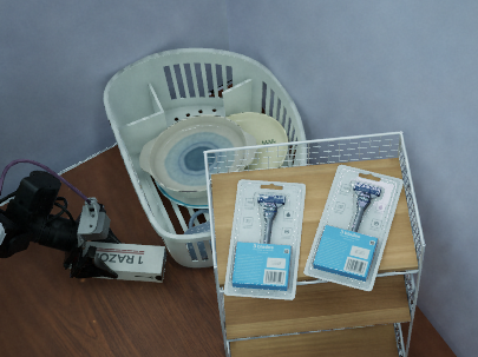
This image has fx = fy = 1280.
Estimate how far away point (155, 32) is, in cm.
234.9
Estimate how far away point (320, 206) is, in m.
1.930
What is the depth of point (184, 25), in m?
2.384
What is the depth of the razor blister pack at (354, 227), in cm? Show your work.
True size ≈ 10.5 cm
Opposite edges: (321, 217), (388, 237)
Size in the image = sqrt((388 - 321)^2 + (237 - 217)^2) = 70 px
Distance = focal length * true size / size in the image = 1280 * 10.5 / 70 = 192.0 cm
